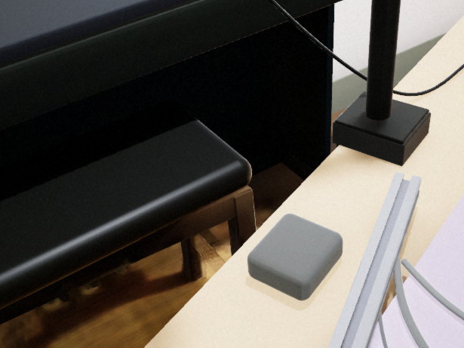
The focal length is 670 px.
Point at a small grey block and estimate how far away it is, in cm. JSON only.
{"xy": [284, 264], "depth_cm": 56.5}
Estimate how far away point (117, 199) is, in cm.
109.4
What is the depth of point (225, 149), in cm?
118.3
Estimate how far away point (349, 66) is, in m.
0.729
